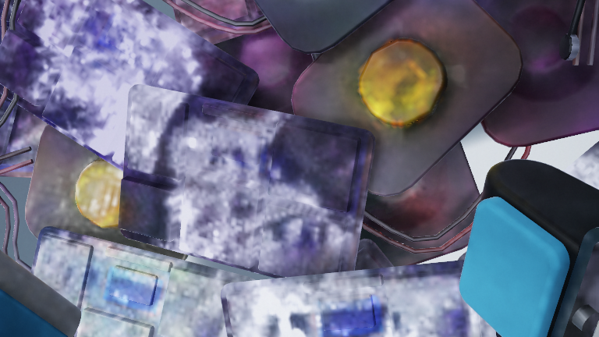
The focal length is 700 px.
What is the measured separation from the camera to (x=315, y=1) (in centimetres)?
16.4

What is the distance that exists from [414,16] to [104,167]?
0.09m

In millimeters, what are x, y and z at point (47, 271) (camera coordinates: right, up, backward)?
(-69, -28, -194)

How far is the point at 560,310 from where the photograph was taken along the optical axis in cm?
10.8

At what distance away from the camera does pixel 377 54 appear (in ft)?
0.53

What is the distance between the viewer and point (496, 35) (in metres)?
0.16

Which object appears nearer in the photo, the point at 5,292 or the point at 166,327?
the point at 5,292

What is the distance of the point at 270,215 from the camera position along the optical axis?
17.4 centimetres

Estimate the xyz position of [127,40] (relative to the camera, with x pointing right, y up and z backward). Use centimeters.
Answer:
(-4.4, 3.3, -18.1)

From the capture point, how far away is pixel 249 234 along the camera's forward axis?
0.18 metres

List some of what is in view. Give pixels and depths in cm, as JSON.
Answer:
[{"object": "circuit board", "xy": [215, 168], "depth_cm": 17.7}, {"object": "thin black rod", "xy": [567, 51], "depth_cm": 16.1}]

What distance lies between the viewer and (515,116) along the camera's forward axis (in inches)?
6.50

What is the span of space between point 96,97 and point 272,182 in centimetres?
5.3

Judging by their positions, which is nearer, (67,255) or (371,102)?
(371,102)

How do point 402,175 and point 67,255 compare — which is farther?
point 67,255

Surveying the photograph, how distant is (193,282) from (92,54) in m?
0.07

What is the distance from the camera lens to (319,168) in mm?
167
